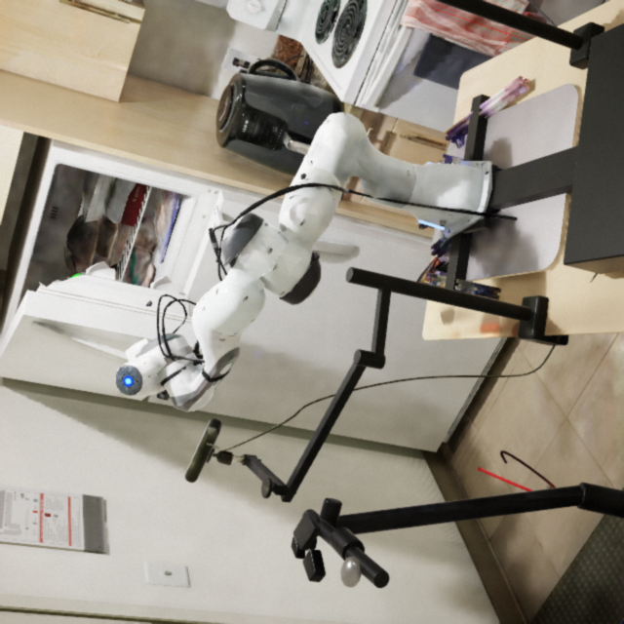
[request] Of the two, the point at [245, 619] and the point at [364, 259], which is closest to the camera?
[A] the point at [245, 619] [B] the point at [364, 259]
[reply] A
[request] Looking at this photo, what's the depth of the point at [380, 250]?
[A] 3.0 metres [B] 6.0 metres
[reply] A
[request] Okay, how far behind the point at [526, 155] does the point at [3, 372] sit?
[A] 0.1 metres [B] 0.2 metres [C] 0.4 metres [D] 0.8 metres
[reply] D
